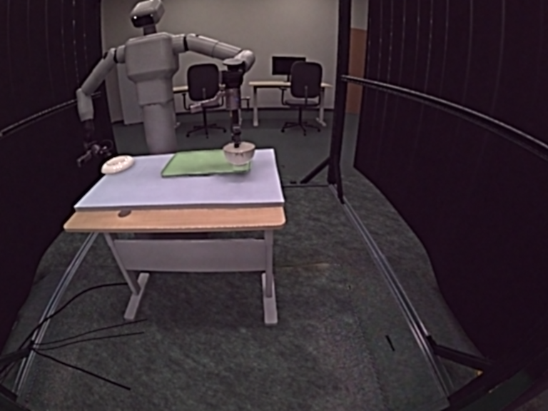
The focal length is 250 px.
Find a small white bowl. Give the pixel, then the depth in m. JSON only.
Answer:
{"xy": [229, 150], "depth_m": 0.918}

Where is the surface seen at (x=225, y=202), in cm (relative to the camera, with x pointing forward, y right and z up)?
(79.5, -15.3, 1.0)

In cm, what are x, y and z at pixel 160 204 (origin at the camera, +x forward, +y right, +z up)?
(78.1, -37.5, 0.4)

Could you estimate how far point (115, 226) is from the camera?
70.4 centimetres

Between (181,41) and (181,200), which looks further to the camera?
(181,41)

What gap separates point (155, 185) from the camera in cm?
89.4

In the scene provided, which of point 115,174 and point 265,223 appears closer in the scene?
point 265,223

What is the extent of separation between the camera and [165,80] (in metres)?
1.077

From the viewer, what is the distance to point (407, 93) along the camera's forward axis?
1007mm

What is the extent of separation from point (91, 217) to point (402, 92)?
144.0cm

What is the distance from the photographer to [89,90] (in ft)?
3.429

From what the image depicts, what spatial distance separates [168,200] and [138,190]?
0.564ft

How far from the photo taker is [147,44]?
93.7cm

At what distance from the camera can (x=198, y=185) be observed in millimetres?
891

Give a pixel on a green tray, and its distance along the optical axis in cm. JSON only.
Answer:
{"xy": [199, 160], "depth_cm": 109.4}

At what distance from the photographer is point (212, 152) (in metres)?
1.172

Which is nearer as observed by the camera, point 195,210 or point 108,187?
point 195,210

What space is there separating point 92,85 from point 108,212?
836mm

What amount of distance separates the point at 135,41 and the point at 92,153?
2.153 feet
